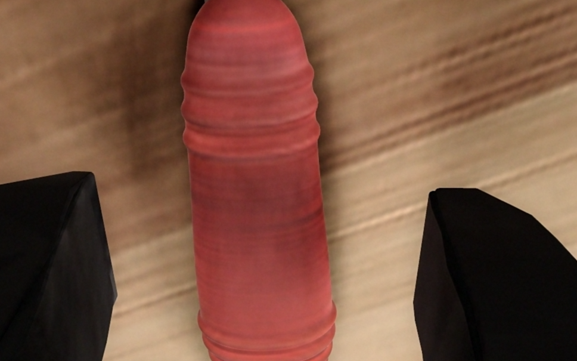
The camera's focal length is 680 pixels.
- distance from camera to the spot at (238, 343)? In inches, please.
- 4.2 in
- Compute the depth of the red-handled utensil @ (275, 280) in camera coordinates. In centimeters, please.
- 9.9 cm
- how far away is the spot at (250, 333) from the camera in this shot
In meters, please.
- 0.105 m
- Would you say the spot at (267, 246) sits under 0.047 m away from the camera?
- no
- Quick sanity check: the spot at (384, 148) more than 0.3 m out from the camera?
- no
